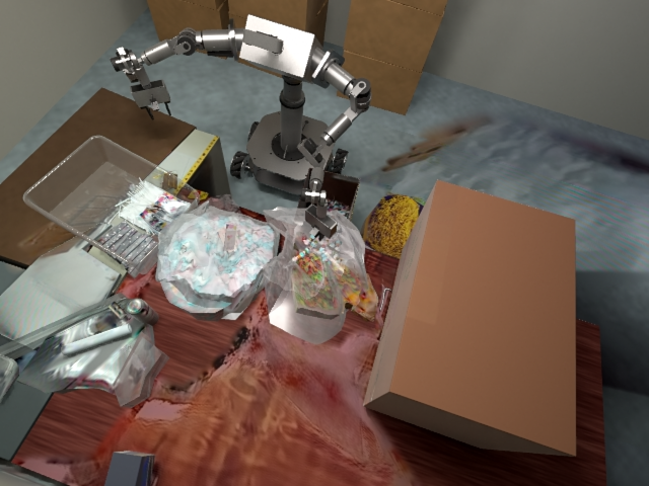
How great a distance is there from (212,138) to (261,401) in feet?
4.419

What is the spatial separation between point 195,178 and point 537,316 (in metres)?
1.627

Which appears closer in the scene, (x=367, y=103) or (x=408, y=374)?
(x=408, y=374)

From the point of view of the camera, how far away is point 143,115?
2.001m

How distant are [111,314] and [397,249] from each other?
150.0 cm

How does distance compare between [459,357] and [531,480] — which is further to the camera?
[531,480]

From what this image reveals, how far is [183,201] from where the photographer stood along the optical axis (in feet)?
5.575

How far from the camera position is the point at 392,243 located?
2242 mm

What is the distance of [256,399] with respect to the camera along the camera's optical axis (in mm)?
1423

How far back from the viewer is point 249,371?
1467 millimetres

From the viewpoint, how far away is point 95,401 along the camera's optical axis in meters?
1.363

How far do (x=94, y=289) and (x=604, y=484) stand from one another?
2.157 meters

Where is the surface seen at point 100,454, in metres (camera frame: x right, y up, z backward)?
(-0.781, -0.739, -1.292)

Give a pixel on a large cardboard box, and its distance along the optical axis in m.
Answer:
(466, 369), 1.002 m

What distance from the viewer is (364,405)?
55.75 inches

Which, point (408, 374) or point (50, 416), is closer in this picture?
point (408, 374)

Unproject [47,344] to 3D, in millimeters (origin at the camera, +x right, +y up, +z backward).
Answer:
(-1035, -380, -1380)

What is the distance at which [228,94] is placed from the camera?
2978mm
